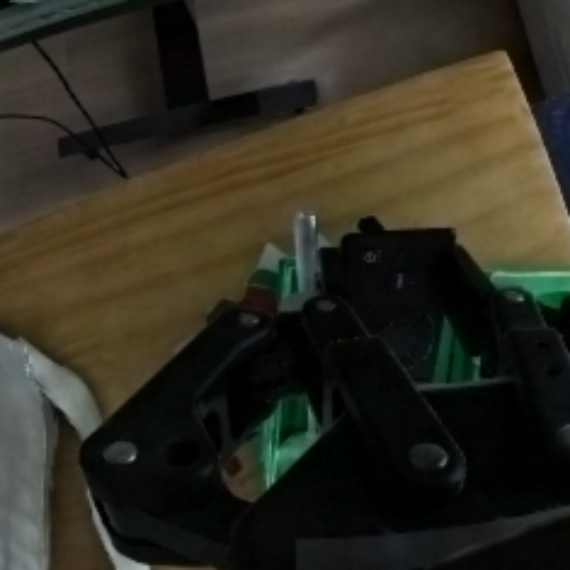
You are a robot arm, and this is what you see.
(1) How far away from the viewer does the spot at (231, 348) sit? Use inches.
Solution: 4.2 inches.
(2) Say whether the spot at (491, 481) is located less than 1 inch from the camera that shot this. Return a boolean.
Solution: False
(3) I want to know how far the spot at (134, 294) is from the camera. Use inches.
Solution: 9.9 inches.
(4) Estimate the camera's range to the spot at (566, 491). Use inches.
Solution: 2.7 inches.
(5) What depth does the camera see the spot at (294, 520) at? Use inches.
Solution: 2.8 inches.
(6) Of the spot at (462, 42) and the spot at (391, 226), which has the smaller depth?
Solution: The spot at (391, 226).
